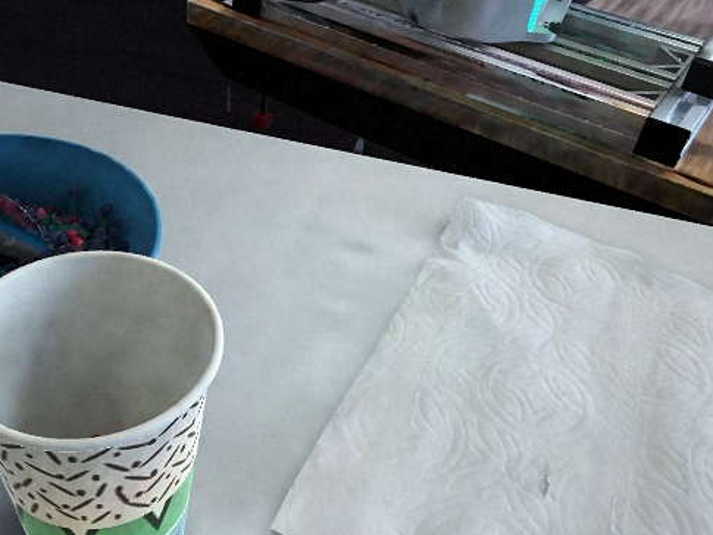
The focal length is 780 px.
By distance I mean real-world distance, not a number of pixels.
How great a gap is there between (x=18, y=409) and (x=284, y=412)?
13.4 centimetres

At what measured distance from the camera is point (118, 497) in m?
0.24

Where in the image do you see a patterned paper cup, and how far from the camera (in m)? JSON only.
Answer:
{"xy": [52, 357], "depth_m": 0.291}

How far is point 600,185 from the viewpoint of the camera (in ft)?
2.50

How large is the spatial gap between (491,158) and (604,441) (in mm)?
459

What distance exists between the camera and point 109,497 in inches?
9.55

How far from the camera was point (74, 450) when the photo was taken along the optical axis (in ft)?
0.70

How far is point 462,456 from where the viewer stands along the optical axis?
0.37m

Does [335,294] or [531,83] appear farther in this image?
[531,83]

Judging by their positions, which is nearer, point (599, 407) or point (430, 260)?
point (599, 407)

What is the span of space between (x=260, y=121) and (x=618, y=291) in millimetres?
672

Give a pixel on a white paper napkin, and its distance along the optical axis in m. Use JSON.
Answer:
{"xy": [566, 407], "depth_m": 0.405}

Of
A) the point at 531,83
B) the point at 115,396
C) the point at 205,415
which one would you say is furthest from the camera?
the point at 531,83

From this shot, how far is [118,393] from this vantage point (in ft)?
1.03

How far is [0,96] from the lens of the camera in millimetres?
575

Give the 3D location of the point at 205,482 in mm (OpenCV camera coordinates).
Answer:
(-68, 96, 342)

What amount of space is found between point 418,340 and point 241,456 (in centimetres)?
12.3

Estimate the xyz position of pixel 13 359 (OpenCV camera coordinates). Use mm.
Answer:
(-126, 34, 275)

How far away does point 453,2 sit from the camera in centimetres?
77.6
